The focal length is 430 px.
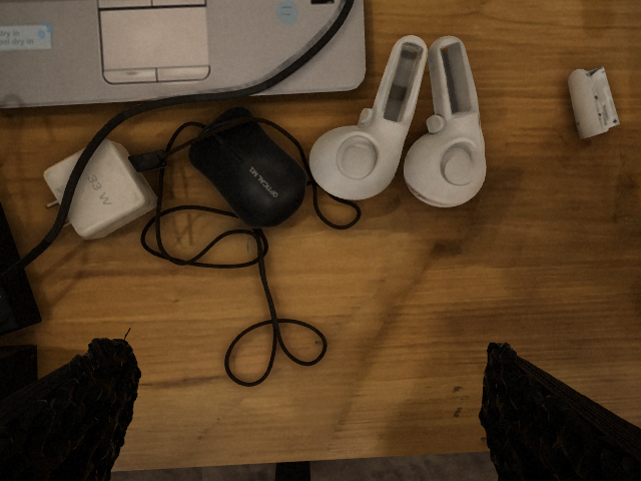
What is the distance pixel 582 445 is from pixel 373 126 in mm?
284

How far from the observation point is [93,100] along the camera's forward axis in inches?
13.40

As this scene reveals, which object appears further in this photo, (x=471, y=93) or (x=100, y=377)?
(x=471, y=93)

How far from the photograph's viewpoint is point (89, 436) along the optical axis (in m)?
0.082

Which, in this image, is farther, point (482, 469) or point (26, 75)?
point (482, 469)

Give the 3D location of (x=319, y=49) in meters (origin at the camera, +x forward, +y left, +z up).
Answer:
(0.340, 0.000, 0.153)

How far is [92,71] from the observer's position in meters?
0.337

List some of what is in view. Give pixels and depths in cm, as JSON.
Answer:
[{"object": "black mouse cord", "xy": [256, 236], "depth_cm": 35.2}, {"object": "white battery pack", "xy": [593, 106], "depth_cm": 34.6}, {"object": "black laptop power cord", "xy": [276, 77], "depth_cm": 33.6}, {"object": "black usb plug", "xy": [143, 162], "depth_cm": 33.8}, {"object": "black computer mouse", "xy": [223, 159], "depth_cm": 33.1}]

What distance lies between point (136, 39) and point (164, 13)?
1.20 inches

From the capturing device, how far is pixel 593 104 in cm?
34.6

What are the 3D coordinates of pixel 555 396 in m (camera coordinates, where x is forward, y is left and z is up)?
(0.072, -0.040, -0.026)

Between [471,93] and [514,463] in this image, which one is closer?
[514,463]

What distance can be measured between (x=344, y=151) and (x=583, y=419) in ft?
0.900

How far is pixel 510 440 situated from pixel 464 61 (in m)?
0.297

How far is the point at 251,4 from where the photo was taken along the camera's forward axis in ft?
1.115

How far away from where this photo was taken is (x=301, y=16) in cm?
34.2

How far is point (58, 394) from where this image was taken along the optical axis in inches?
2.76

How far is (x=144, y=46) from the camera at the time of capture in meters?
0.338
